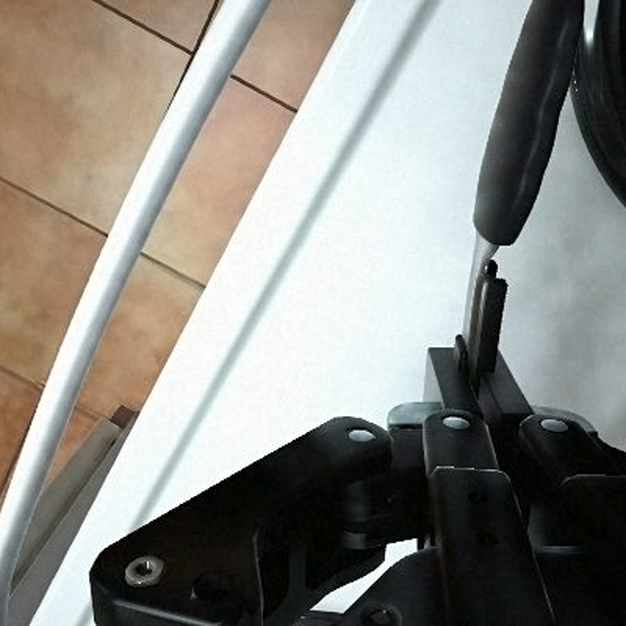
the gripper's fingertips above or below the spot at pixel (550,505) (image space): above
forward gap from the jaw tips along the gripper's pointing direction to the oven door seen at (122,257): 149 mm
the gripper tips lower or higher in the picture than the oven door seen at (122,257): lower
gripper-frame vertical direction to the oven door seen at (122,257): down
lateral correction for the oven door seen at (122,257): 139 mm to the left
